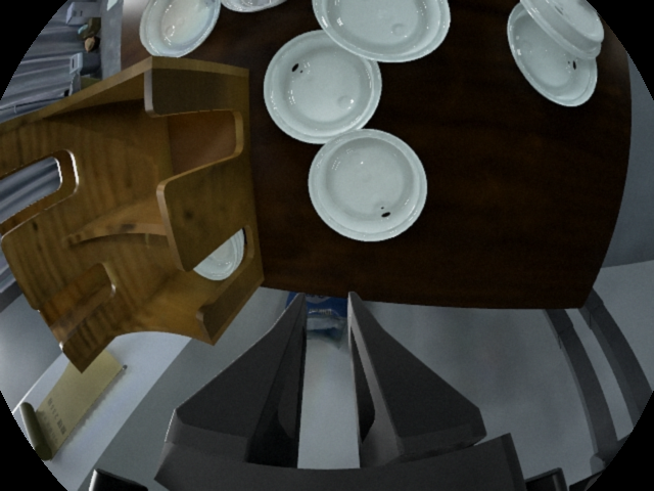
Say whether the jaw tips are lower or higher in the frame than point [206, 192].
In the frame, the jaw tips appear lower than point [206, 192].
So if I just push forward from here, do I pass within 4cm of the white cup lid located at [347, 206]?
yep
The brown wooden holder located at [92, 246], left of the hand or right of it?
To line up with the brown wooden holder located at [92, 246], the gripper must shift left.
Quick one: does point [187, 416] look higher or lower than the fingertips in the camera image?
In the camera image, point [187, 416] appears lower than the fingertips.
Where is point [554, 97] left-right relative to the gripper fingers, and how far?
The horizontal offset in the image from the tool tip to point [554, 97] is 17cm right.
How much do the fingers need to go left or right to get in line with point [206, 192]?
Taken left-right from the claw, point [206, 192] is located 9cm left.
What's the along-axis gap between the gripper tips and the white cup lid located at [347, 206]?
Along where the gripper points, the separation between its tips and the white cup lid located at [347, 206] is 11cm.
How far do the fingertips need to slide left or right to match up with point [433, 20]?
The off-center distance of point [433, 20] from the gripper centerline is 7cm right.
